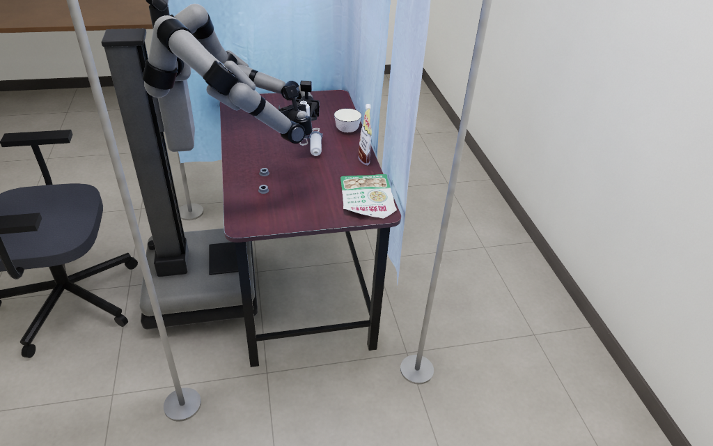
Prompt: Is pixel (285, 209) or is pixel (68, 333) the farther one from the camera?
Response: pixel (68, 333)

Prompt: Tell me the distance from the viewpoint to the white bowl @ (350, 125). Use m.
Response: 2.30 m

Prompt: Which object lies further away from the lens, pixel (464, 297) or pixel (120, 437)?
Response: pixel (464, 297)

Prompt: What's the depth of pixel (407, 432) in this frame, in m?
Response: 2.09 m

Prompt: Figure out whether pixel (242, 410) or pixel (303, 244) is nearer the camera.
Response: pixel (242, 410)

